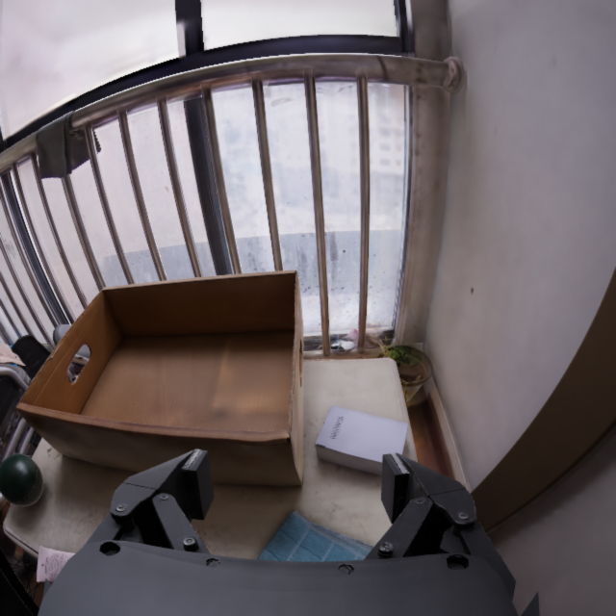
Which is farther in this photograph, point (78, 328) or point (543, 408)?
point (78, 328)

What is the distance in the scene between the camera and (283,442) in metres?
0.223

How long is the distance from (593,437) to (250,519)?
15.19 inches

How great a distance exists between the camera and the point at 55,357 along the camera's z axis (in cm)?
31.8

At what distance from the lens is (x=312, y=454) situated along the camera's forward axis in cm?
31.7

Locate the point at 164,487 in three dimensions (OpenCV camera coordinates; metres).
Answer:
(-0.048, 0.060, 0.082)

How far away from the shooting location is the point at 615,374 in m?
0.189

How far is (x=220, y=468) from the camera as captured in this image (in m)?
0.258

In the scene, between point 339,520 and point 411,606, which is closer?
point 411,606

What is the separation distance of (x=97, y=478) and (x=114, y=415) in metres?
0.102

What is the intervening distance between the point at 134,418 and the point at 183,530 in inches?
14.65

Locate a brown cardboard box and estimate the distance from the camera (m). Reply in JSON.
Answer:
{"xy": [195, 395], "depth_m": 0.390}

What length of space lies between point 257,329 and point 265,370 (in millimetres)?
90

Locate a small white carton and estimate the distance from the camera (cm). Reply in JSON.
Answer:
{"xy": [358, 447], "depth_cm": 28.8}

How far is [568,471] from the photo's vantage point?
24.0 cm

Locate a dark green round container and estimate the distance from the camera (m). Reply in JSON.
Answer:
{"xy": [28, 501], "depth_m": 0.208}

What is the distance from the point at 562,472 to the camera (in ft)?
0.813

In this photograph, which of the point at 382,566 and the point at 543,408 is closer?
the point at 382,566

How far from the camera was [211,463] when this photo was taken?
0.825 ft

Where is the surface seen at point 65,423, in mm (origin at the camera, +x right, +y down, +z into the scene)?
(-253, 121, 230)
